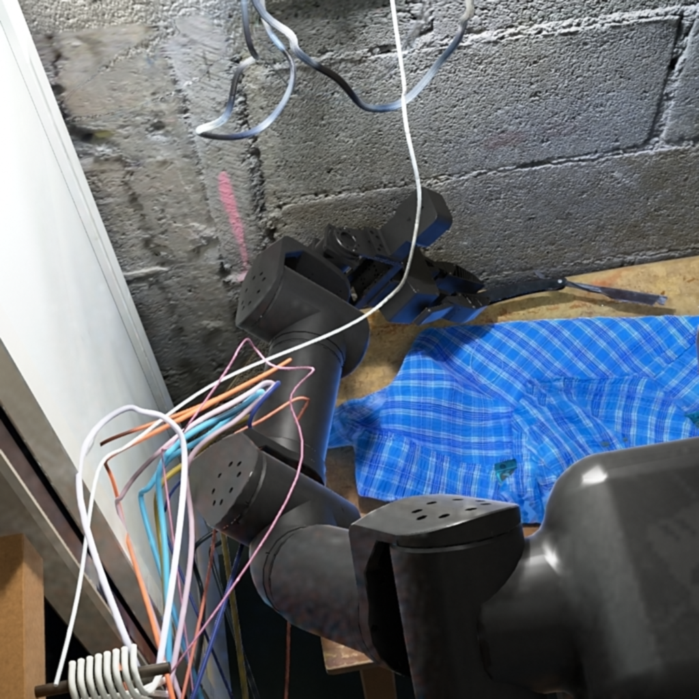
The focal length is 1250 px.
Pixel [515, 110] is at a depth of 1.29 m.
The black handled folding razor at [536, 285] has a depth from the camera of 1.50 m.
The Euclidean distance from the white hanging cable at [405, 88] to pixel [275, 235] measures 0.43 m.
When pixel [275, 235] and the white hanging cable at [405, 88] are compared by distance to the camera, the closer is the white hanging cable at [405, 88].
The range from the camera to the dark hanging cable at [338, 81] is 1.12 m.
The image puts pixel [18, 618] at a depth of 0.82 m.
Measured from the camera, the closer of pixel [259, 156] and pixel [18, 63] is pixel [18, 63].
The camera is separated from pixel [611, 190] by 1.44 m.
